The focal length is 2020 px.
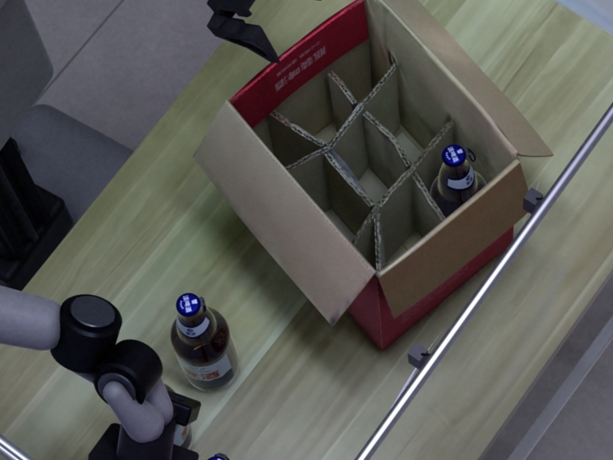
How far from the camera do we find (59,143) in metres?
3.25

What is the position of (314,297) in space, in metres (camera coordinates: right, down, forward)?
(0.009, 0.077, 2.313)

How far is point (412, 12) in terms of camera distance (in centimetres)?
241.8

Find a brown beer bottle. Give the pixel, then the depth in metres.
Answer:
(210,372), 2.427 metres

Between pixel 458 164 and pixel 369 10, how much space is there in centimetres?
22.6

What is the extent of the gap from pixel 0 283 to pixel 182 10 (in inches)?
27.25

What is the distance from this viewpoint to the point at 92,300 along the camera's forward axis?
2.05 metres

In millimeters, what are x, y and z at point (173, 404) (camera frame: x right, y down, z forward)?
(-142, 186, 2162)

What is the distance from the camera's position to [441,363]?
2.49 metres

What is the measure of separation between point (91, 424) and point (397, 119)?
0.54m

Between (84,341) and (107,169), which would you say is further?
(107,169)

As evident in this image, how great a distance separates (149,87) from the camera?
11.493 ft

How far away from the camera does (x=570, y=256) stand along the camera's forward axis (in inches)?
99.49

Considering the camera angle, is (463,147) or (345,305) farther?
(463,147)

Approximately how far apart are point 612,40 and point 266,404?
26.02 inches

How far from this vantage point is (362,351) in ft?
8.21

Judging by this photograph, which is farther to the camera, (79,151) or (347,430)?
(79,151)

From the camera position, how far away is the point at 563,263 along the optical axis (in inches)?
99.39
